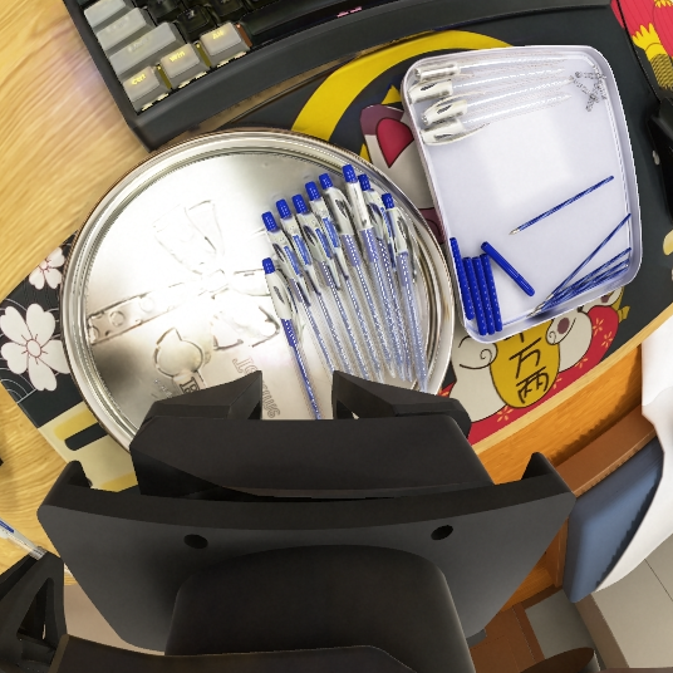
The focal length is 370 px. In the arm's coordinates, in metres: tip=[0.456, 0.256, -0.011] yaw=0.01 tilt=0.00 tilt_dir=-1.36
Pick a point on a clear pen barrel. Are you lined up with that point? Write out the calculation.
Clear pen barrel: at (543, 102)
Going straight down, the gripper lands at: (292, 324)
Gap right in the image ~ 0.160 m
Gap up in the image ~ 0.152 m
Image right, in the arm's axes = (cos(yaw), sin(yaw)) = (cos(0.01), sin(0.01)) = (1.000, 0.010)
Image up, in the arm's axes = (-sin(yaw), cos(yaw)) = (-0.010, 1.000)
Move = gap right * image right + gap up * image up = 0.160 * (1.000, 0.010) + 0.152 * (-0.010, 1.000) = (0.158, 0.154) m
Target = tip + move = (0.456, 0.256) + (0.158, 0.154) = (0.614, 0.410) m
Distance to move = sqrt(0.158**2 + 0.154**2) = 0.221 m
Lined up (within 0.02 m)? 0.221 >= 0.02, so no
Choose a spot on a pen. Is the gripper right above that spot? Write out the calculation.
Pen: at (338, 206)
Going straight down, the gripper lands at: (292, 324)
Gap right in the image ~ 0.025 m
Gap up in the image ~ 0.071 m
Image right, in the arm's axes = (cos(yaw), sin(yaw)) = (cos(0.01), sin(0.01)) = (1.000, 0.010)
Image up, in the arm's axes = (-sin(yaw), cos(yaw)) = (-0.010, 1.000)
Move = gap right * image right + gap up * image up = 0.025 * (1.000, 0.010) + 0.071 * (-0.010, 1.000) = (0.024, 0.071) m
Target = tip + move = (0.456, 0.256) + (0.024, 0.071) = (0.480, 0.327) m
Distance to move = sqrt(0.024**2 + 0.071**2) = 0.075 m
Lined up (within 0.02 m)? 0.075 >= 0.02, so no
